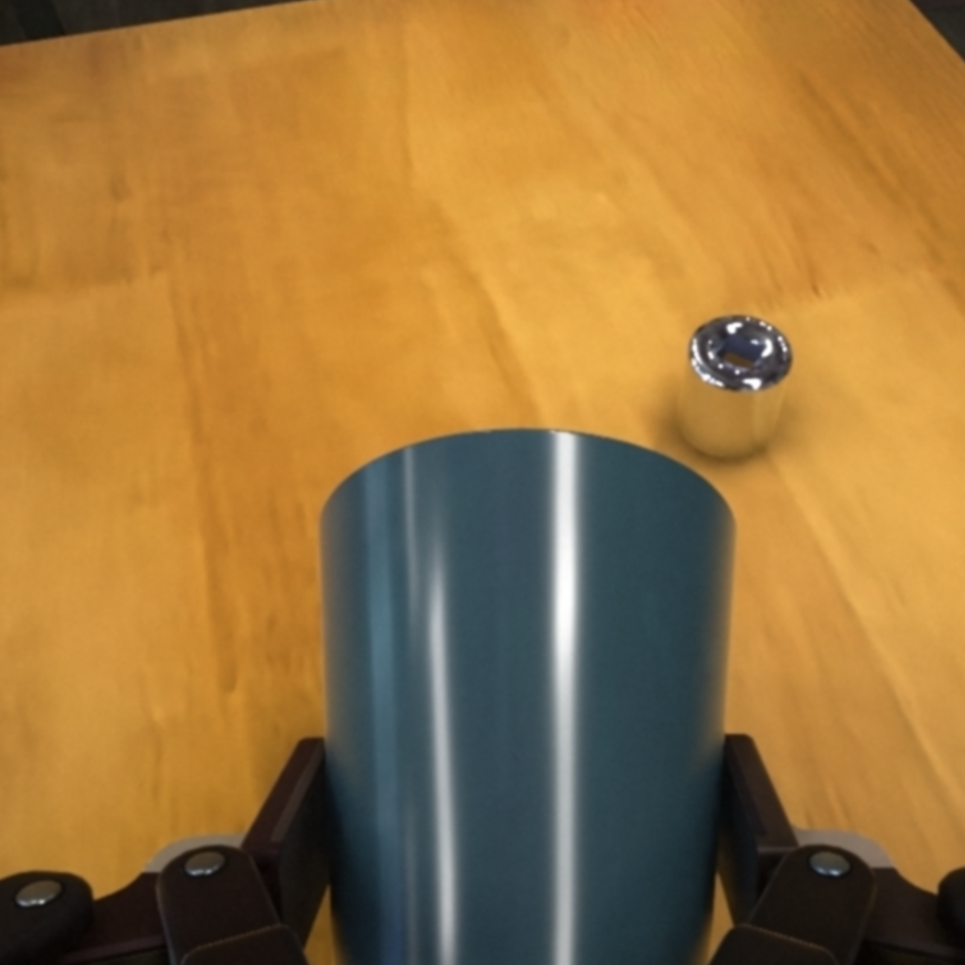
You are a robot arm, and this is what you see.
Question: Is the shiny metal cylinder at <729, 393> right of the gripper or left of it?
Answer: Pretty sure it's right.

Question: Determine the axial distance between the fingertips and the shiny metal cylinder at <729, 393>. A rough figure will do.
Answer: Approximately 9 centimeters.

